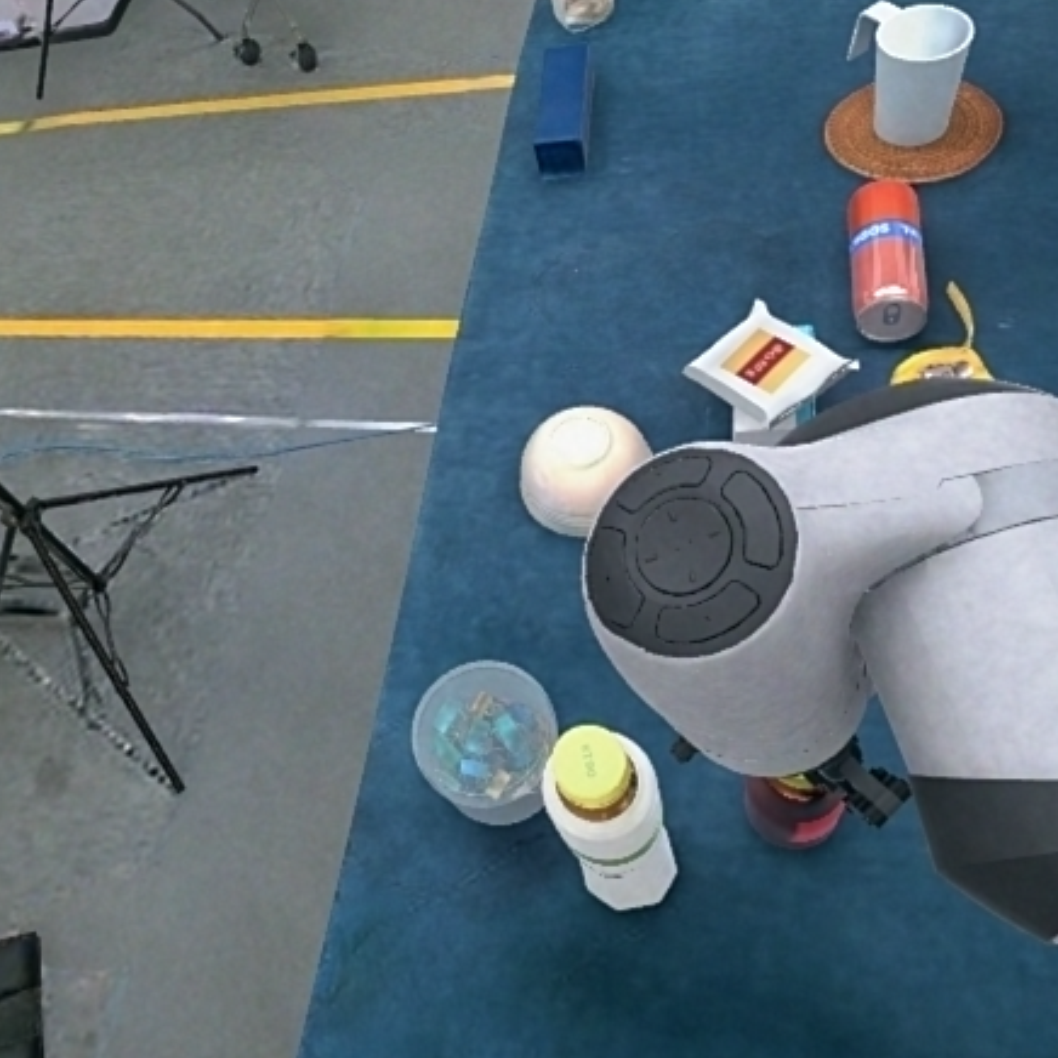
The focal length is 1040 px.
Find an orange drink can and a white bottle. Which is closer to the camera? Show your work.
Orange drink can: pixel (894, 226), depth ≈ 88.9 cm
White bottle: pixel (619, 833), depth ≈ 55.4 cm
Compare the depths: 55.4 < 88.9
Closer to the camera: white bottle
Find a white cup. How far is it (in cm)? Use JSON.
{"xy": [930, 54], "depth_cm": 99.0}
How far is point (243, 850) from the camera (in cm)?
154.5
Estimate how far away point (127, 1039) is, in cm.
143.8
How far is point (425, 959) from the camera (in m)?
0.71
